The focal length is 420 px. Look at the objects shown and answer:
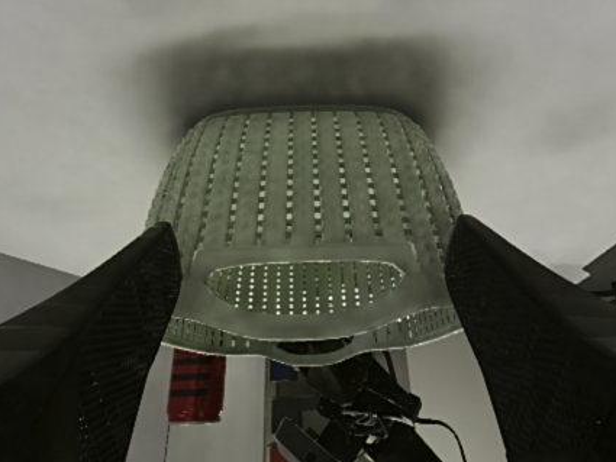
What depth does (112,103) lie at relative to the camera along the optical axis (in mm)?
188

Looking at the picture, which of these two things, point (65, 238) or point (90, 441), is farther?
point (65, 238)

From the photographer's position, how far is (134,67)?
0.541 ft

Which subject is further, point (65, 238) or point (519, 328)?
point (65, 238)

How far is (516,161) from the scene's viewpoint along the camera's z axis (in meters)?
0.251

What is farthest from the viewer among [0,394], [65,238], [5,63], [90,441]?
[65,238]

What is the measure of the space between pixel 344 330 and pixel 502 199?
22.1 cm

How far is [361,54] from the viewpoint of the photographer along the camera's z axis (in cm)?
15.9

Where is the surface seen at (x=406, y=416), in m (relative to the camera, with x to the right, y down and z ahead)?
(0.084, 0.149, 0.383)

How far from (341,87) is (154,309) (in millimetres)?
119

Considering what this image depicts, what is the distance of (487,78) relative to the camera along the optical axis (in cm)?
17.5

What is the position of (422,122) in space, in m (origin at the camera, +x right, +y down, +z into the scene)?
(0.059, -0.057, 0.208)

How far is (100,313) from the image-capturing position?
8.7cm

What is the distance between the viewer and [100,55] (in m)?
0.158

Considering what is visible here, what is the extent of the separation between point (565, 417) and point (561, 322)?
0.015 meters

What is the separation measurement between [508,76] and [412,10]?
0.206 feet

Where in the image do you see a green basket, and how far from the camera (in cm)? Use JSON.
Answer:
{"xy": [219, 210], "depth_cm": 16.1}

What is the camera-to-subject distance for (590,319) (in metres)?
0.075
